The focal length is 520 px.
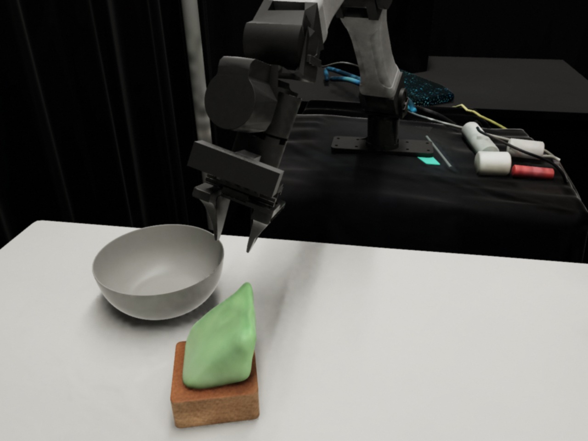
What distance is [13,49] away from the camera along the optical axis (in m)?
1.10

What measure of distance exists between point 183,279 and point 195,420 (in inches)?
10.13

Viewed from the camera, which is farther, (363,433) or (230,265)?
(230,265)

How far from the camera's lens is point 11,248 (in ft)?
2.77

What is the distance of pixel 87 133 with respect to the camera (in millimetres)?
1452

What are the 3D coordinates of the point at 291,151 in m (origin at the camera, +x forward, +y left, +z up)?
(1.062, 0.006, 0.139)

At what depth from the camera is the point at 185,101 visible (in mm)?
2108

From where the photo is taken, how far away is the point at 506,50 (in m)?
2.19

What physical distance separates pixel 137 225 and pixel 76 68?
58.2cm

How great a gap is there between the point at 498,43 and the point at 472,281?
5.784 ft

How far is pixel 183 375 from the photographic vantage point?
0.54 meters

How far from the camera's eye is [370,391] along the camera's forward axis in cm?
58.0

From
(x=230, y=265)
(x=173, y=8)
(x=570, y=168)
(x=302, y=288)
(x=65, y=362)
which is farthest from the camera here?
(x=173, y=8)

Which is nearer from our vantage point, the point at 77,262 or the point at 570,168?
the point at 77,262

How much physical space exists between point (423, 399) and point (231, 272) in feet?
1.10

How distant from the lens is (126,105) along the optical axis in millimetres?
1657

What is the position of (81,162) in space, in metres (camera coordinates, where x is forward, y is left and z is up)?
(1.432, 0.581, 0.158)
